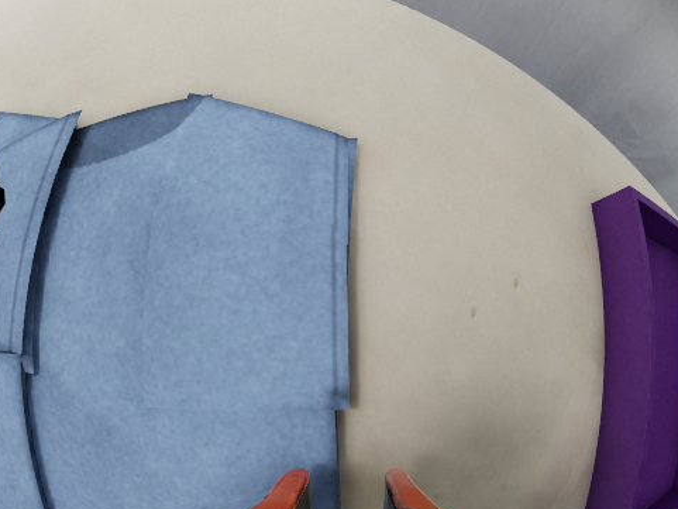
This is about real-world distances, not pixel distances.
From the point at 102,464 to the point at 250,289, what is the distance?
101 millimetres

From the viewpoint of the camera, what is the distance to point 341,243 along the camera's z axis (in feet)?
0.447

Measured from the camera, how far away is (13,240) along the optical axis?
98 mm

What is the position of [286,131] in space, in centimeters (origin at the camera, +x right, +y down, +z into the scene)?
(-2.4, -5.7, 14.5)

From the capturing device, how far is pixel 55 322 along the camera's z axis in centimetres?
10.3

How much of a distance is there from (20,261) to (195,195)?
89mm

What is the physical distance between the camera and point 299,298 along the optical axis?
0.126 meters

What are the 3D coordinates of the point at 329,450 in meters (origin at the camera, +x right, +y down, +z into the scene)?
(-0.005, 0.077, 0.115)

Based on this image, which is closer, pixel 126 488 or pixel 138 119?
pixel 126 488

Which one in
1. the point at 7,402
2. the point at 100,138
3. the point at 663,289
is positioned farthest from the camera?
the point at 663,289

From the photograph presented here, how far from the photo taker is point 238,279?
122 millimetres

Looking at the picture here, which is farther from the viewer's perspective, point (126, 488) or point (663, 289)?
point (663, 289)

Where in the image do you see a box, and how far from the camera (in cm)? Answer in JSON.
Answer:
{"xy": [656, 450], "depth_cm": 15.8}

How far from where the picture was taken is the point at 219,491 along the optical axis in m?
0.101

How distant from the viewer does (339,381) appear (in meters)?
0.121

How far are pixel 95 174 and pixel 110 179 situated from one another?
1.1 cm

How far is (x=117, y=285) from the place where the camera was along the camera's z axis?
0.372 ft

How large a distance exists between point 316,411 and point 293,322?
3.6cm
